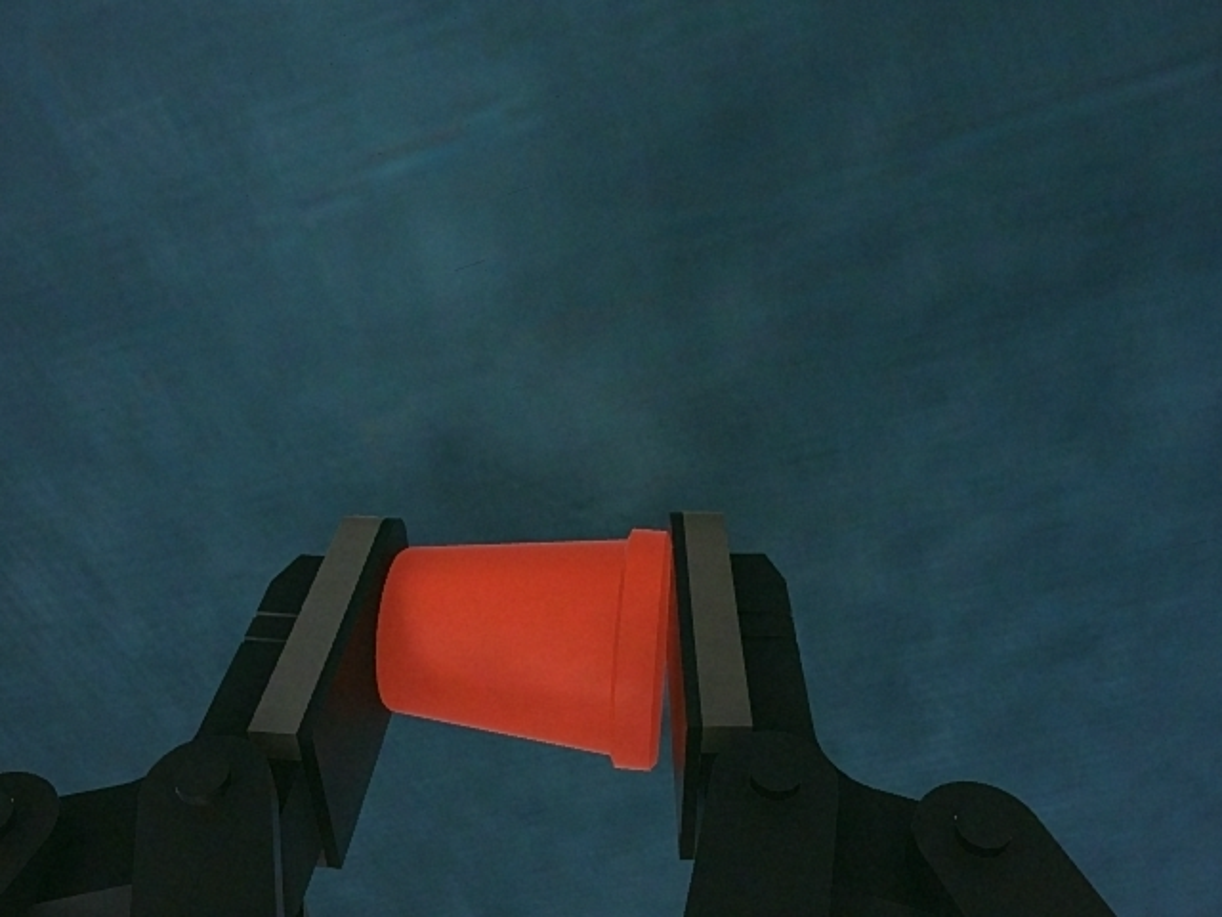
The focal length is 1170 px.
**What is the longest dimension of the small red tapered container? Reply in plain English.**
Roughly 34 mm at its longest.

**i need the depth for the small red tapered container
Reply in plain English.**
It's about 136 mm away.

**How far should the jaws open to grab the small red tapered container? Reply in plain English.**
Looks like 23 mm.

